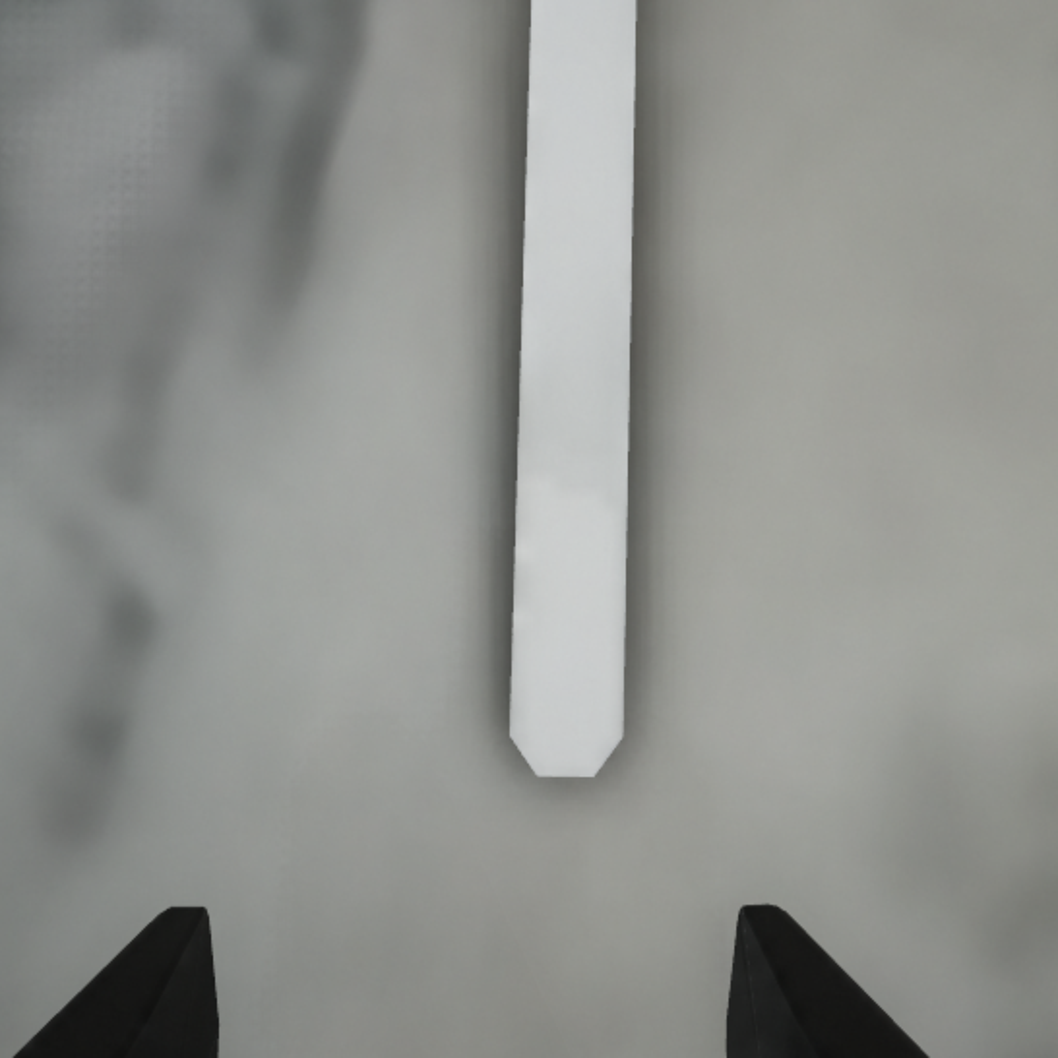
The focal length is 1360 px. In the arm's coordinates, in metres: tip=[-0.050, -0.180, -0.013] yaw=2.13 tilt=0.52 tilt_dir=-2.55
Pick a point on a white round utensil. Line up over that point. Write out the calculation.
White round utensil: at (570, 256)
Spot straight below the gripper: (487, 811)
Error right in the image ~ 0.010 m
Error up in the image ~ 0.068 m
Image right, in the arm's axes = (cos(yaw), sin(yaw)) = (cos(2.13), sin(2.13)) = (-0.531, 0.848)
Image up, in the arm's axes = (-sin(yaw), cos(yaw)) = (-0.848, -0.531)
Move = error right * image right + error up * image up = 0.010 * (-0.531, 0.848) + 0.068 * (-0.848, -0.531) = (-0.063, -0.028) m
Goal = tip + move = (-0.050, -0.180) + (-0.063, -0.028) = (-0.113, -0.208) m
Distance to move = sqrt((-0.063)**2 + (-0.028)**2) = 0.069 m
Already lined up (within 0.02 m)? 0.069 >= 0.02, so no
